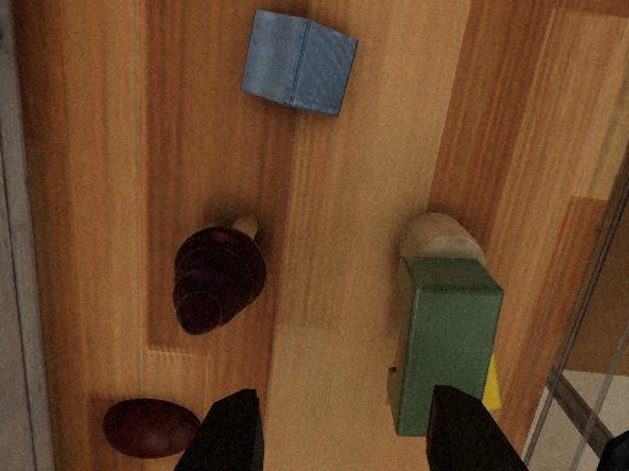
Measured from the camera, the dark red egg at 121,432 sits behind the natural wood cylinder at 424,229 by 3.7 centimetres.
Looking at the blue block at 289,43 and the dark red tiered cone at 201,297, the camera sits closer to the dark red tiered cone.
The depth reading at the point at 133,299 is 21.4 centimetres.
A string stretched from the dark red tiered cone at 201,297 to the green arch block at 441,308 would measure 7.6 centimetres.
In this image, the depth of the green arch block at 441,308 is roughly 14.9 centimetres.
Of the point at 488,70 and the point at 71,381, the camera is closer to the point at 488,70.
